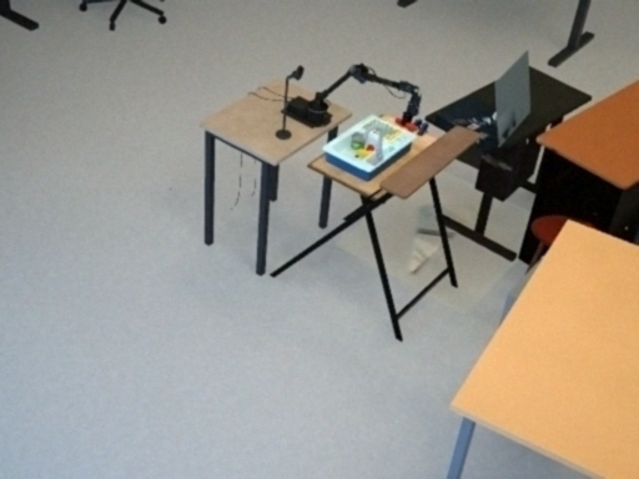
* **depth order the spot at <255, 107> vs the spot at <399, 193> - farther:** spot at <255, 107>
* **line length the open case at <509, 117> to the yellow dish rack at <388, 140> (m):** 0.76
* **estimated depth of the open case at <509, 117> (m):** 4.67
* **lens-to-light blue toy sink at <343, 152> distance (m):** 4.26
